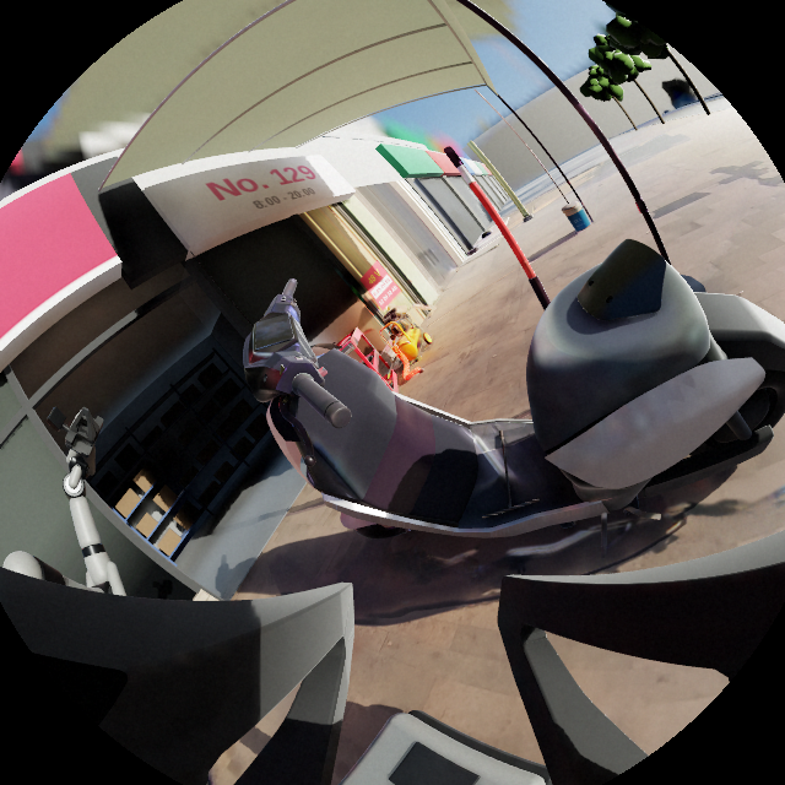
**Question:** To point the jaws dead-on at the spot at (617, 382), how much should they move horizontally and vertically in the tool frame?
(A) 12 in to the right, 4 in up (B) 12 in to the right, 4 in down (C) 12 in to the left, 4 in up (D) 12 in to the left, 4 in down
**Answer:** (A)

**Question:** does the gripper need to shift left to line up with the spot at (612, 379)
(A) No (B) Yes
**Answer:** (A)

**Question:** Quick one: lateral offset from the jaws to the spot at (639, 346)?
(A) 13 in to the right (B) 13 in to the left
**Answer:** (A)

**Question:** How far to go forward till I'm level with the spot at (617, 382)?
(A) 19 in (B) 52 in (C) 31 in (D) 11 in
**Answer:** (D)

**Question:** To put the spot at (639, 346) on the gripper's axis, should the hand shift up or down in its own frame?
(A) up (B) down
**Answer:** (A)

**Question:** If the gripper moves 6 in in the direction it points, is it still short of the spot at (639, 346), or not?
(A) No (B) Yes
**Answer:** (B)

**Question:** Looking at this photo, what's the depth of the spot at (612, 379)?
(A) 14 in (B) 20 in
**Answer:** (A)

